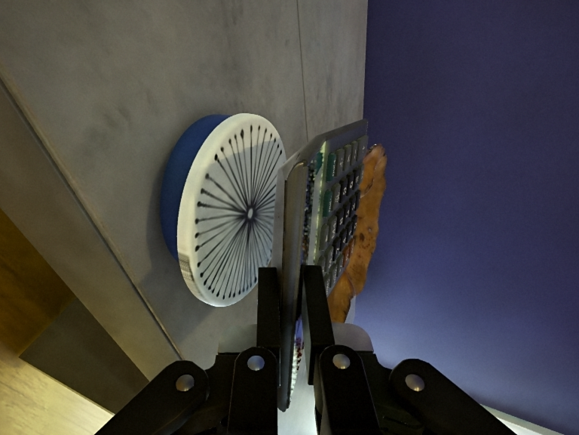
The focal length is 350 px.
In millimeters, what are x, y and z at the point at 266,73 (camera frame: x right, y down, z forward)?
(-16, -100, 243)

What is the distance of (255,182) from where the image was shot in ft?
0.616

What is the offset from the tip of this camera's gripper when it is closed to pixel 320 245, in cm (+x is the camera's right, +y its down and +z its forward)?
(1.5, -1.3, 3.5)

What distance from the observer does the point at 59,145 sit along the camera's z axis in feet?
0.386

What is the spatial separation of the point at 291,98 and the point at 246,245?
15.1 cm

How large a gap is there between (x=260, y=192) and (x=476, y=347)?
877mm

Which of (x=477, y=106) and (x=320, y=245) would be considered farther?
(x=477, y=106)

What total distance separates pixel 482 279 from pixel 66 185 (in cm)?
75.6

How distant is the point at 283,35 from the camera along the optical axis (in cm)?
25.6

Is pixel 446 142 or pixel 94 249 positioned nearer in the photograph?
pixel 94 249

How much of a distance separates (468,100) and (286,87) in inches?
13.14

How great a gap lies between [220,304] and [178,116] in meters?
0.097

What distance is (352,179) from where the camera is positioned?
8.01 inches

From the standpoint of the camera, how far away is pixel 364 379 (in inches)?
3.62

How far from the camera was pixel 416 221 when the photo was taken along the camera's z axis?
2.219 ft

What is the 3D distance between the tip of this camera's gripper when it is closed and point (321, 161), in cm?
5.2

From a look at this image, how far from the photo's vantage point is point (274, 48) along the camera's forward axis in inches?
9.72

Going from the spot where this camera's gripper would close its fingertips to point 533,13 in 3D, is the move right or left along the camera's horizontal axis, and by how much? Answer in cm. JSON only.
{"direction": "right", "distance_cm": 27.1}

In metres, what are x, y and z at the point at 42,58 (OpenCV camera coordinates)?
(-0.079, -0.051, 0.107)

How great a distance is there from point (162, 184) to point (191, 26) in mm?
77

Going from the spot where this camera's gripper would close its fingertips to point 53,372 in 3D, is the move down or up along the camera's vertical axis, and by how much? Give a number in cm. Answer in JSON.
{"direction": "down", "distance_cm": 35.3}

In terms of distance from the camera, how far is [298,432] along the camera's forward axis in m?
0.570

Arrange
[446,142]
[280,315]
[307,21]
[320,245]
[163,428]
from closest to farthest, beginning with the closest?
[163,428] → [280,315] → [320,245] → [307,21] → [446,142]

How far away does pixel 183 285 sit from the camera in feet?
0.661

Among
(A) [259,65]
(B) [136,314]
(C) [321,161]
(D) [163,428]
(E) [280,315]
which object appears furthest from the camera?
(A) [259,65]

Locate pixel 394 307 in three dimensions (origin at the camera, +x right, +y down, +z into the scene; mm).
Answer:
(260, 225, 892)

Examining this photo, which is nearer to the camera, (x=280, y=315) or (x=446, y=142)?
(x=280, y=315)
